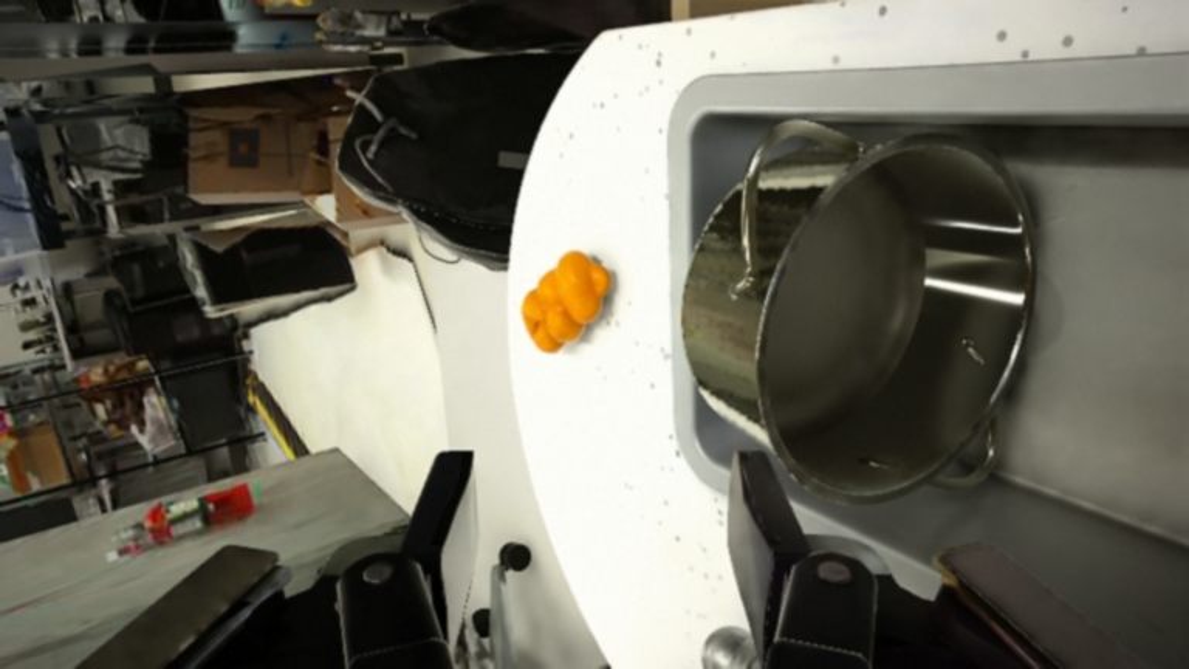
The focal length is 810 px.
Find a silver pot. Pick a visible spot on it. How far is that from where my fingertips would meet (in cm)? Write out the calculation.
Where the fingertips would meet: pixel (604, 483), depth ≈ 16.4 cm
Silver pot: pixel (816, 284), depth ≈ 33.5 cm
Ahead = object depth − fingertip depth = 33.5 − 16.4 = 17.1 cm
Right of the fingertips ≈ 9.0 cm
Down from the fingertips ≈ -5.1 cm
Distance = √(ahead² + right² + down²) = √(17.1² + 9.0² + (-5.1)²) = 20.0 cm
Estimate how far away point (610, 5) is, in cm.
106.0
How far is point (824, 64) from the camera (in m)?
0.283
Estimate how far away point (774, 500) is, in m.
0.138
